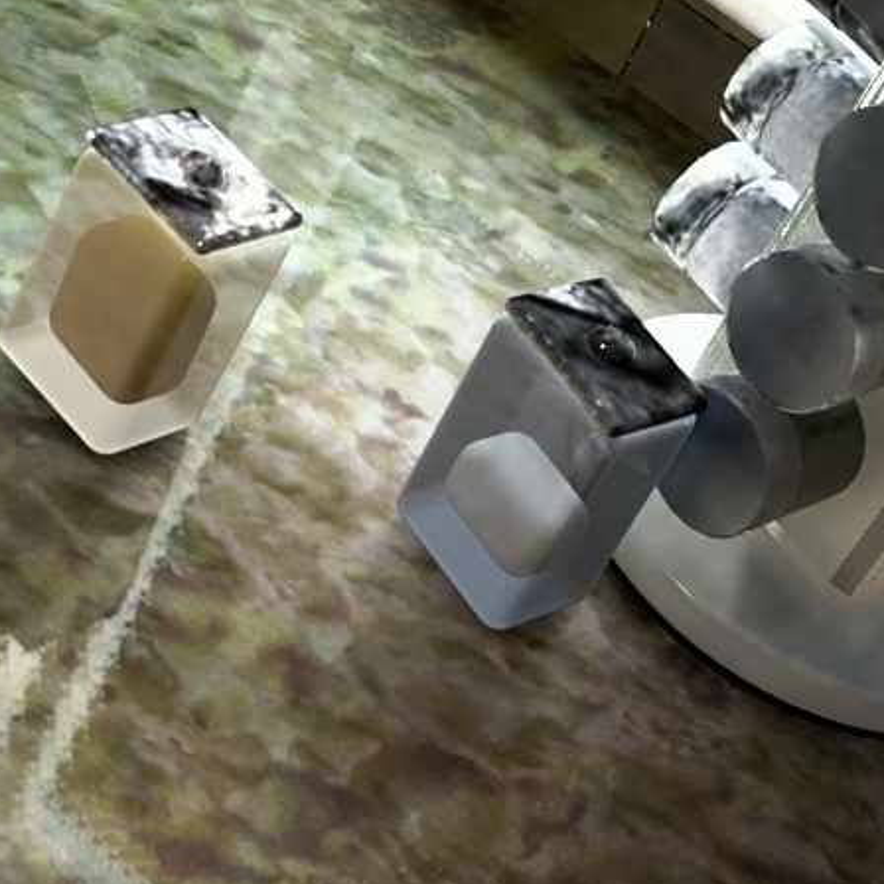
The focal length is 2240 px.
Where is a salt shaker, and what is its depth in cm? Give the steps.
Position in the image: (508, 442)
Endpoints: (456, 589), (633, 311)
Span in pixels = √((633 - 456)² + (589 - 311)²) = 330 px
True span ≈ 10.2 cm
Distance = focal length × true span / span in pixels = 2240 × 10.2 / 330 = 69.2 cm
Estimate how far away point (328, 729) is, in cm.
63.3
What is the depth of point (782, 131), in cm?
74.0
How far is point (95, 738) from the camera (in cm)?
60.0
